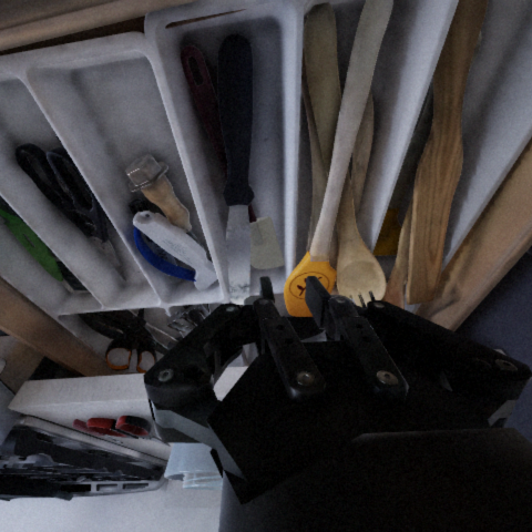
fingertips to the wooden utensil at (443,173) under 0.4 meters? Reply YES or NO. YES
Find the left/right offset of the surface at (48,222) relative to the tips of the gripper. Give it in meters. Left by 0.258 meters
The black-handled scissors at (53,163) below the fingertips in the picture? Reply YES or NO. NO
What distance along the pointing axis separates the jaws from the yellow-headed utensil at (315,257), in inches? 3.5 inches
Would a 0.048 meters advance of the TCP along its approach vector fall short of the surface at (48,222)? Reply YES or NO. YES
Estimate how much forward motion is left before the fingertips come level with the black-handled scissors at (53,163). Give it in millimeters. 83 millimeters
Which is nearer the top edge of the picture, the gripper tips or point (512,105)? Point (512,105)
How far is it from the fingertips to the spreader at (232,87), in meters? 0.166 meters
